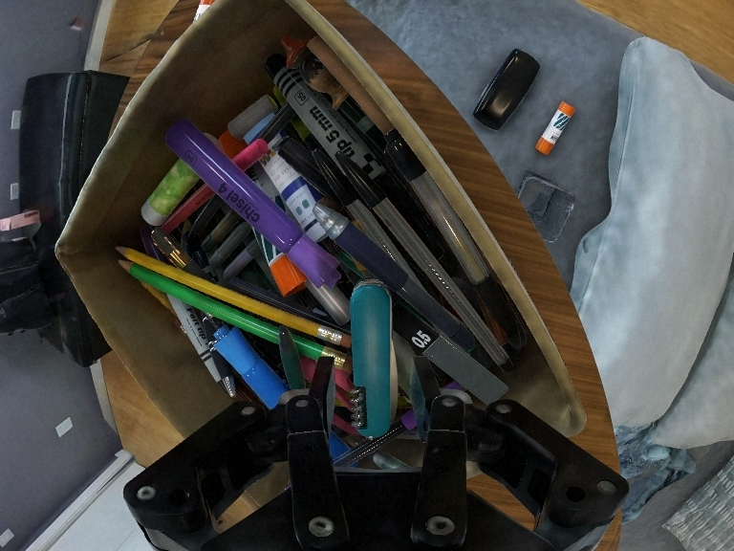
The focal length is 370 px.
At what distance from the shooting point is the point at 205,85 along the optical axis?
0.161 metres

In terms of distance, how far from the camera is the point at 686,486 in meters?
0.718

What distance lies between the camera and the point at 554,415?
140 millimetres

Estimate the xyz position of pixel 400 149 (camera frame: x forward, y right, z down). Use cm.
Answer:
(14.1, 1.4, -5.0)

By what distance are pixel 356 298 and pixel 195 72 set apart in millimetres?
134

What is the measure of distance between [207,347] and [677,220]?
1.991ft

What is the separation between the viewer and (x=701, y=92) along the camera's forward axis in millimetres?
357

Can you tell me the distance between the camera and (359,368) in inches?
6.89

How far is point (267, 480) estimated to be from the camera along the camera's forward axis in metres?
0.211

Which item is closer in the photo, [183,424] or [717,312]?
[183,424]

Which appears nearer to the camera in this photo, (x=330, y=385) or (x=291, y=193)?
(x=330, y=385)

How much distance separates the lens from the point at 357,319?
0.167 meters

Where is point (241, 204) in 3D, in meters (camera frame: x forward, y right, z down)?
(0.169, -0.061, -0.035)

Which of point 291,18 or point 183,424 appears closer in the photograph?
point 291,18

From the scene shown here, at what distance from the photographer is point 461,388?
0.195m

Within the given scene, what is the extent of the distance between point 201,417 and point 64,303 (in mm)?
1440

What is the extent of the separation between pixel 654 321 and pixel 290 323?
0.566m
